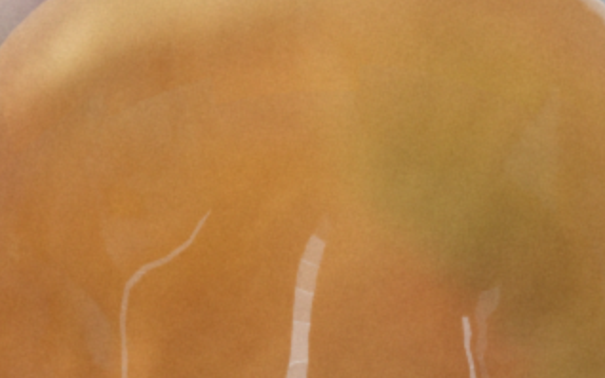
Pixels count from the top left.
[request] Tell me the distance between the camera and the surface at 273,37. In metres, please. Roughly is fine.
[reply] Looking through the camera, the surface at 273,37 is about 0.09 m away.
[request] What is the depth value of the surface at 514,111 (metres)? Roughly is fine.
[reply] The surface at 514,111 appears at a camera distance of 0.09 m.
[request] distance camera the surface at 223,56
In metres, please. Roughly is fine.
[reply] Relative to the camera, the surface at 223,56 sits at a depth of 0.09 m.
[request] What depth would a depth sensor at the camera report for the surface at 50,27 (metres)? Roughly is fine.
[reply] From the lens, the surface at 50,27 is about 0.10 m away.
